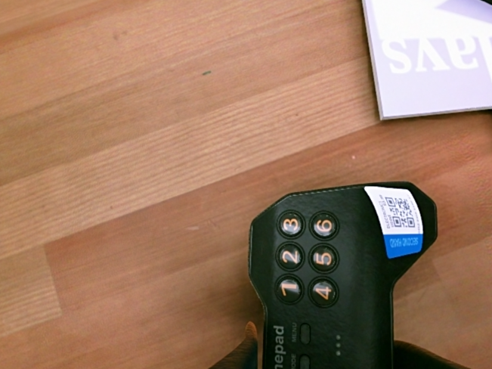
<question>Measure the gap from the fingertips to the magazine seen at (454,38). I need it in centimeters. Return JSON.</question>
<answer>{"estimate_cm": 18.6}</answer>
